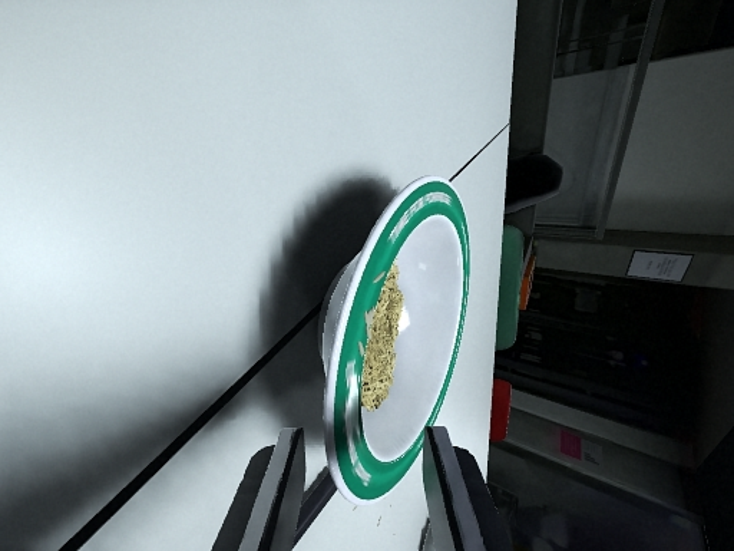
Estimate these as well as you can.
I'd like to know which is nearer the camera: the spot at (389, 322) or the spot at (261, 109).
The spot at (261, 109)
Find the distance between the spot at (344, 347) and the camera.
9.5 cm
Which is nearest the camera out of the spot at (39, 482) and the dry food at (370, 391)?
The spot at (39, 482)
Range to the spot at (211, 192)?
10.0 cm
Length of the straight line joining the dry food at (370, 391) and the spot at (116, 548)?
10.7 cm
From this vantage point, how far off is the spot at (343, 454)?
10.5 cm
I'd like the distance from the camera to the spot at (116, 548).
9.2 cm
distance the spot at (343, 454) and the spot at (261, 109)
13.0 cm
